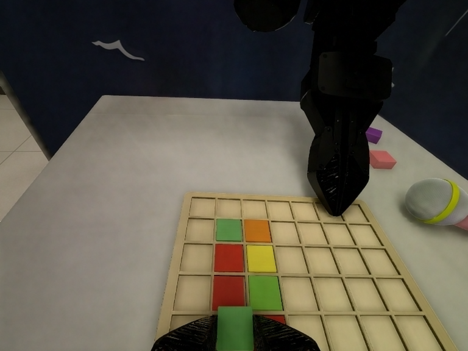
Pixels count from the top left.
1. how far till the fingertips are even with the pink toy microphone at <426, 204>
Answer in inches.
about 2.6 inches
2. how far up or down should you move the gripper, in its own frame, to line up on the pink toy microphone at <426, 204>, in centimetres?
8.4 centimetres up
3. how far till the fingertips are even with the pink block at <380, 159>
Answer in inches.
about 5.8 inches
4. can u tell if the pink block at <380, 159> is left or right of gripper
right
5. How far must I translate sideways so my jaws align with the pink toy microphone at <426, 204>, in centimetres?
20.7 centimetres to the right
